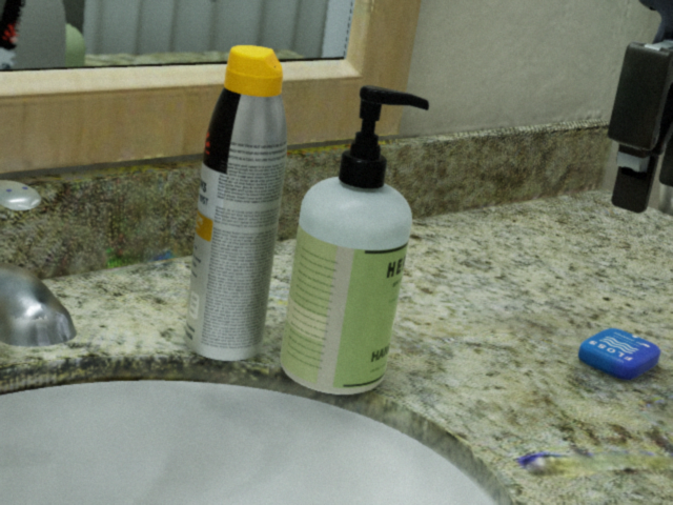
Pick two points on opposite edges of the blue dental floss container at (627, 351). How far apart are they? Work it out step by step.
Physical size ≈ 4.9 cm
Edge pixels: (586, 339), (652, 368)
Apparent size = sqrt((652 - 586)^2 + (368 - 339)^2) = 72 px
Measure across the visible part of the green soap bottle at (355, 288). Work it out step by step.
Physical size ≈ 6.7 cm
Edge pixels: (291, 278), (399, 295)
Apparent size = sqrt((399 - 291)^2 + (295 - 278)^2) = 109 px
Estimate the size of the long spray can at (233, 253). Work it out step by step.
Physical size ≈ 16.9 cm
Edge pixels: (221, 359), (251, 95)
Apparent size = sqrt((251 - 221)^2 + (359 - 95)^2) = 266 px
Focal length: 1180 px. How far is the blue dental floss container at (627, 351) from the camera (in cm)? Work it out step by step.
Distance from the camera = focal length * physical size / apparent size = 1180 * 4.9 / 72 = 80.3 cm
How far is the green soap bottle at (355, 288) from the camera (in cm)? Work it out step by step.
Distance from the camera = focal length * physical size / apparent size = 1180 * 6.7 / 109 = 72.5 cm
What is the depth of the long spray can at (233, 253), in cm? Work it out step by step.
Distance from the camera = focal length * physical size / apparent size = 1180 * 16.9 / 266 = 75.0 cm
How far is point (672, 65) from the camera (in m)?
0.68
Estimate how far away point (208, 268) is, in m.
0.73
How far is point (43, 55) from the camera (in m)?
0.77
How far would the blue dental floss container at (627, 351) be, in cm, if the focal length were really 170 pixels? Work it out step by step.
Distance from the camera = focal length * physical size / apparent size = 170 * 4.9 / 72 = 11.6 cm
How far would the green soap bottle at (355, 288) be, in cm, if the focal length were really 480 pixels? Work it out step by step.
Distance from the camera = focal length * physical size / apparent size = 480 * 6.7 / 109 = 29.5 cm
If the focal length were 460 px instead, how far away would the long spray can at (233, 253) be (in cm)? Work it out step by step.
Distance from the camera = focal length * physical size / apparent size = 460 * 16.9 / 266 = 29.2 cm
